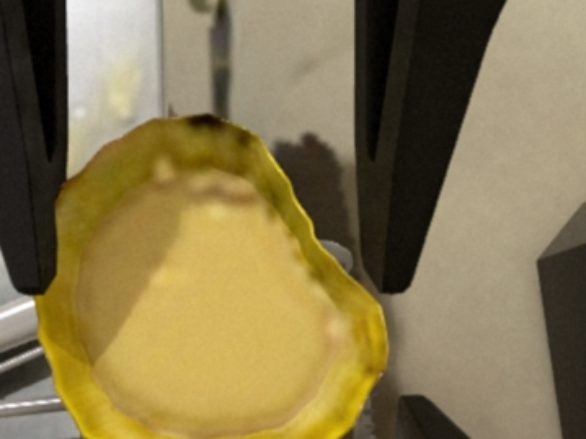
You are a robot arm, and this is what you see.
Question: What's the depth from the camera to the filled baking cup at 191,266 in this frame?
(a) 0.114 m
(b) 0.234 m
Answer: (a) 0.114 m

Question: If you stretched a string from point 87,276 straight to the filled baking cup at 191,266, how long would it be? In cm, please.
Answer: 1.3 cm

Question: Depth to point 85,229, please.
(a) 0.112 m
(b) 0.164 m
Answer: (a) 0.112 m

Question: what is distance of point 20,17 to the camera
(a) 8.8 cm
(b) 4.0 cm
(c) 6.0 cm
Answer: (a) 8.8 cm

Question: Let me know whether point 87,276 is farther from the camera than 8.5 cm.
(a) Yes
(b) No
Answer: (a) Yes

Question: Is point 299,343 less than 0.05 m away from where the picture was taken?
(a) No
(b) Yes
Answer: (a) No

